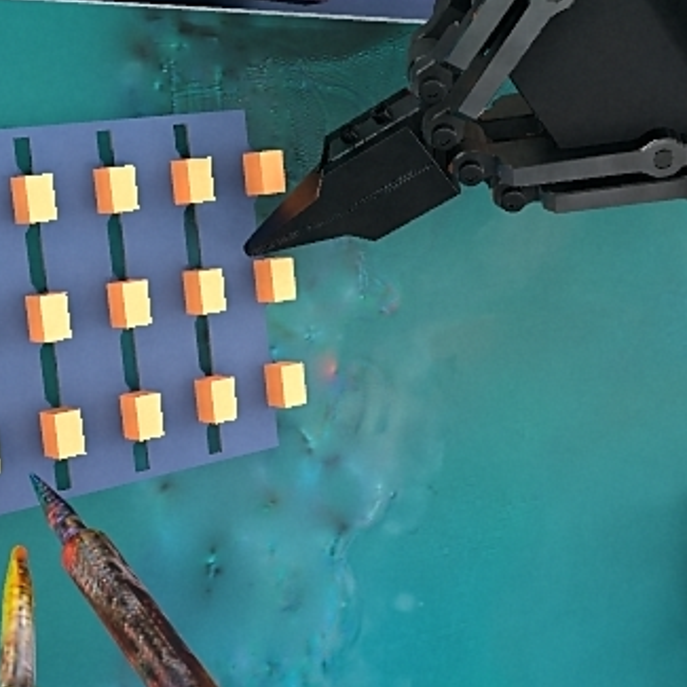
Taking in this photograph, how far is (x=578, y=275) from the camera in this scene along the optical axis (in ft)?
1.585

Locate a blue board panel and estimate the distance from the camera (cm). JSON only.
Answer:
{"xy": [96, 428], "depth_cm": 36.4}

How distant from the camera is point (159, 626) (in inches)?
7.02

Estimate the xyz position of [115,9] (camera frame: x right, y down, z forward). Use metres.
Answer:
(-0.060, -0.088, 0.365)

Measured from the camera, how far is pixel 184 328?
0.381 metres

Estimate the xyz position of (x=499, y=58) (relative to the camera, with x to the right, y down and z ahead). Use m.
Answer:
(0.035, -0.065, 0.325)

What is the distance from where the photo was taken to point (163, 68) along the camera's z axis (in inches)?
14.78

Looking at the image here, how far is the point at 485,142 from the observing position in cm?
35.9

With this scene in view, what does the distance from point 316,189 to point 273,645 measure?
13.6 cm

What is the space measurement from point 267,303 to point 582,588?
17.0 cm

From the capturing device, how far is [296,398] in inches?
15.59

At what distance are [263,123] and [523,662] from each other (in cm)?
20.4

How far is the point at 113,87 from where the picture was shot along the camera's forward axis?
366 millimetres

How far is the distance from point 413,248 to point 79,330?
0.121 meters

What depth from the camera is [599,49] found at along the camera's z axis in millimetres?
331
